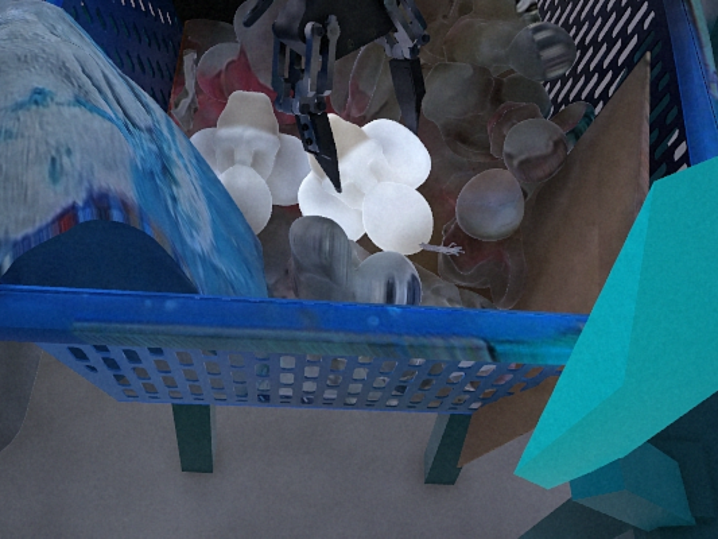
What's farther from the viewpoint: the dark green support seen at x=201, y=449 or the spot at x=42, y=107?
The farther one is the dark green support seen at x=201, y=449.

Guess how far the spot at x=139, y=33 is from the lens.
Approximately 0.582 metres.

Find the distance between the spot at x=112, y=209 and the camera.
That's 0.370 metres.

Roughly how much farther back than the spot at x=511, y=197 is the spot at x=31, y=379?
Estimated 0.388 metres.

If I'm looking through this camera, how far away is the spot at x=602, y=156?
About 0.483 metres from the camera.

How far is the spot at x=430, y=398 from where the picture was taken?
About 0.511 metres from the camera.

